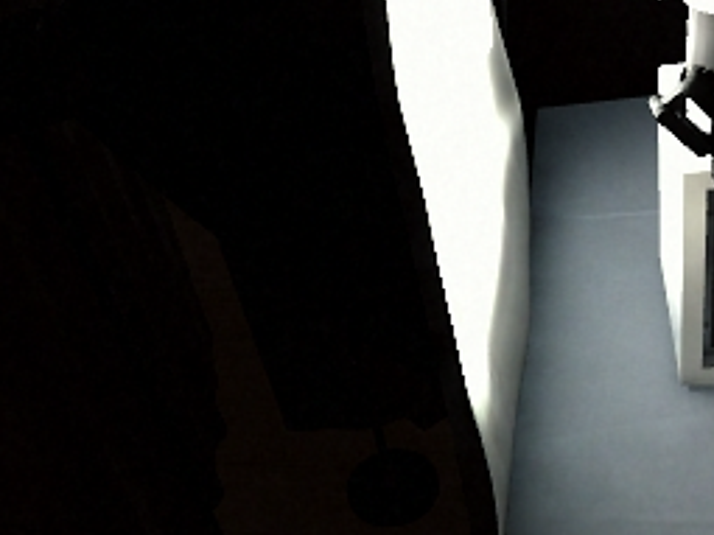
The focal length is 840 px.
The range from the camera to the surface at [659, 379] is 88 cm.
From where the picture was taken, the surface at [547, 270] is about 108 cm away.
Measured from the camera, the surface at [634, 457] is 81 cm away.
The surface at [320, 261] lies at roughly 86 cm from the camera.
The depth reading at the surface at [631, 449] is 82 cm.
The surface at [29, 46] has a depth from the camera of 85 cm.
